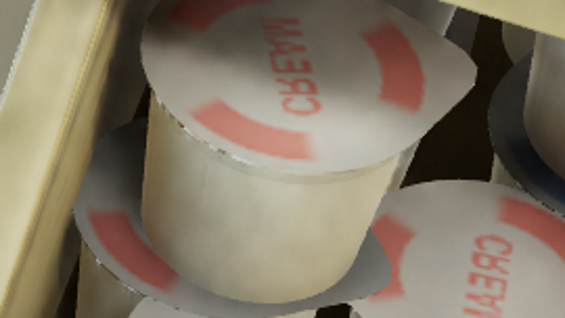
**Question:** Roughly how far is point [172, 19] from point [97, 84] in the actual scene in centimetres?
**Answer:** 1.3

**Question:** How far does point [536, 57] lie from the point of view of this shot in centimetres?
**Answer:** 52.8

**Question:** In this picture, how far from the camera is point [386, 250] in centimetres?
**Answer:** 51.7

